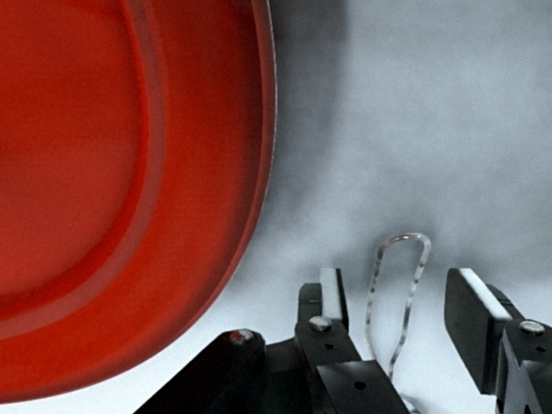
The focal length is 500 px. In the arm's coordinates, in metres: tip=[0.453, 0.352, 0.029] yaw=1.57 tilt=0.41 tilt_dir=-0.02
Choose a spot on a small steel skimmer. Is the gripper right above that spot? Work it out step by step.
Small steel skimmer: at (366, 335)
Going straight down, the gripper lands at: (389, 277)
Error right in the image ~ -0.006 m
Error up in the image ~ -0.029 m
Image right, in the arm's axes = (cos(yaw), sin(yaw)) = (cos(1.57), sin(1.57)) = (0.001, 1.000)
Image up, in the arm's axes = (-sin(yaw), cos(yaw)) = (-1.000, 0.001)
Move = error right * image right + error up * image up = -0.006 * (0.001, 1.000) + (-0.029) * (-1.000, 0.001) = (0.029, -0.006) m
Goal = tip + move = (0.453, 0.352) + (0.029, -0.006) = (0.482, 0.346) m
Distance to move = sqrt(0.029**2 + (-0.006)**2) = 0.030 m
Lined up (within 0.02 m)? 0.030 >= 0.02, so no
